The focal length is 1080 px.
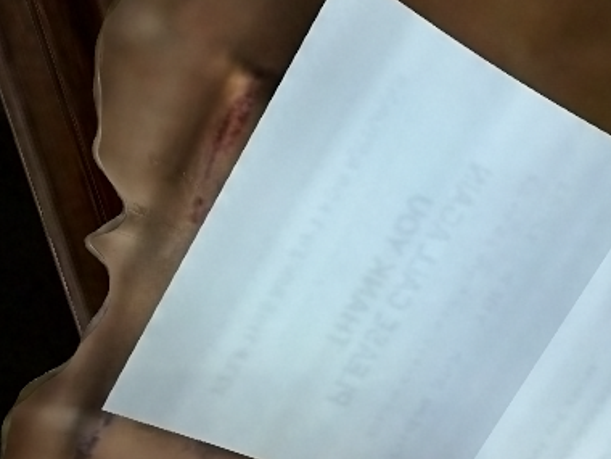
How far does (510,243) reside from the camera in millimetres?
185

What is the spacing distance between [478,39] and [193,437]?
8.1cm

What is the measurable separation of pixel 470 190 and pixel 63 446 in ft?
0.263

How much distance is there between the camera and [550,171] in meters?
0.182

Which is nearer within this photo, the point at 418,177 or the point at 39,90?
the point at 418,177

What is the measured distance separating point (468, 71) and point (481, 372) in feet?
0.174

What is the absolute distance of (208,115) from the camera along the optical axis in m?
0.173

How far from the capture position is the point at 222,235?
0.167 meters

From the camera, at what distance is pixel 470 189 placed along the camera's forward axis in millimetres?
181

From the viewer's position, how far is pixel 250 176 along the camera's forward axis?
165 mm

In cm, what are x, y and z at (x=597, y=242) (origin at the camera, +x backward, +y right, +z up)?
(-18.5, 5.0, -0.2)

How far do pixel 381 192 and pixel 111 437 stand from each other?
0.200 ft

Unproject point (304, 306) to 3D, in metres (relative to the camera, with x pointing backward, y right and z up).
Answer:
(-0.179, 0.000, -0.013)

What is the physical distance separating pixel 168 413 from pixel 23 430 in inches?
0.94

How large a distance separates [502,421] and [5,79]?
11.4 centimetres

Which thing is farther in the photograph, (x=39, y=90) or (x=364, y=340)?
(x=39, y=90)

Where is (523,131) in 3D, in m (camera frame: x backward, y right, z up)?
(-0.180, 0.036, 0.016)

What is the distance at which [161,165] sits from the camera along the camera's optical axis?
0.569 feet

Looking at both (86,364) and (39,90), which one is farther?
(39,90)

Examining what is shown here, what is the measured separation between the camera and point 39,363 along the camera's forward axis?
542 millimetres

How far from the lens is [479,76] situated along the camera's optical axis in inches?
6.89
